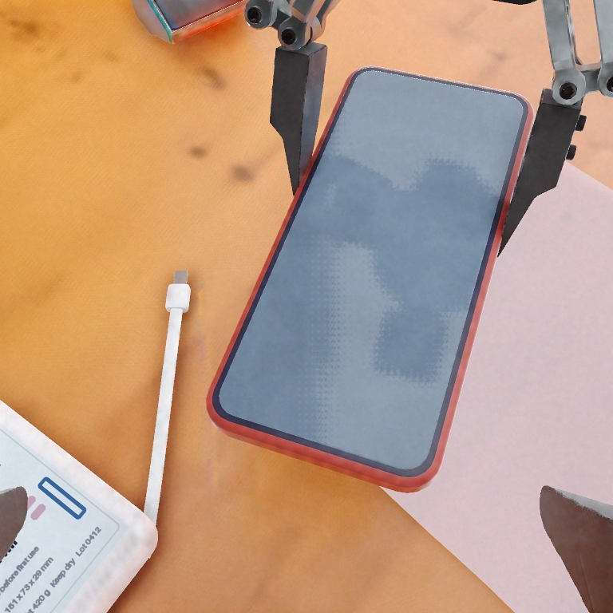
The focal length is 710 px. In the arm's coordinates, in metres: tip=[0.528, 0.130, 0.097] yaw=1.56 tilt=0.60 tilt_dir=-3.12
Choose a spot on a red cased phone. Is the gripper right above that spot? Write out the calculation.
Red cased phone: at (334, 330)
Where the gripper would land: (303, 574)
Offset right in the image ≈ 0.012 m
Offset up in the image ≈ 0.066 m
Image right, in the arm's axes = (cos(yaw), sin(yaw)) = (cos(1.56), sin(1.56)) = (0.011, 1.000)
Image up, in the arm's axes = (-sin(yaw), cos(yaw)) = (-1.000, 0.011)
Move = offset right × image right + offset up × image up = 0.012 × (0.011, 1.000) + 0.066 × (-1.000, 0.011) = (-0.066, 0.013) m
Target = tip + move = (0.528, 0.130) + (-0.066, 0.013) = (0.462, 0.143) m
Distance to move = √((-0.066)² + 0.013²) = 0.067 m
Lined up (within 0.02 m)? 0.067 ≥ 0.02, so no
